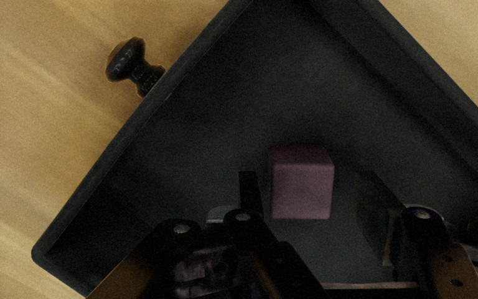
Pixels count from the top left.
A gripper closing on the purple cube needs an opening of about 2.7 cm.
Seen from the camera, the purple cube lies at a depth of 16.3 cm.
